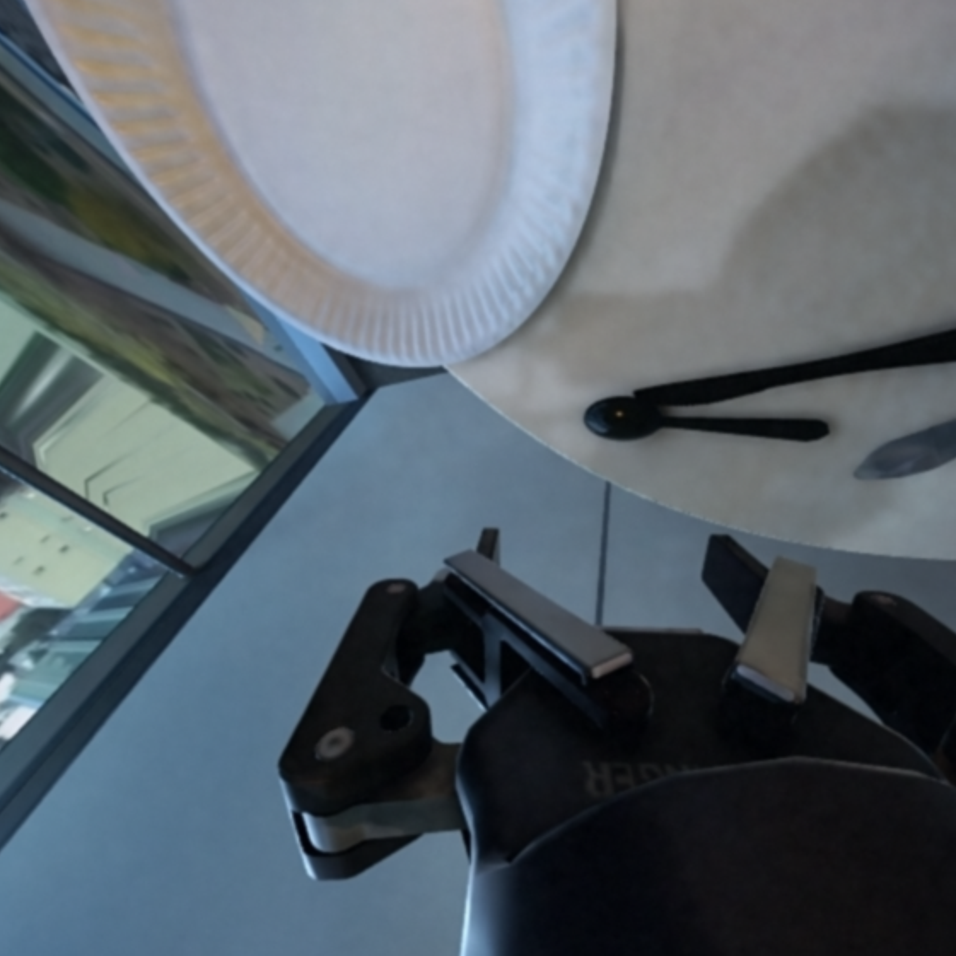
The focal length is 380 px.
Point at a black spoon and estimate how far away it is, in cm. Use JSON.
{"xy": [623, 410], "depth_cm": 24.3}
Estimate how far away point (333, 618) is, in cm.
77.7
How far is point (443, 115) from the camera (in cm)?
16.2
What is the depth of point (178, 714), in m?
0.730
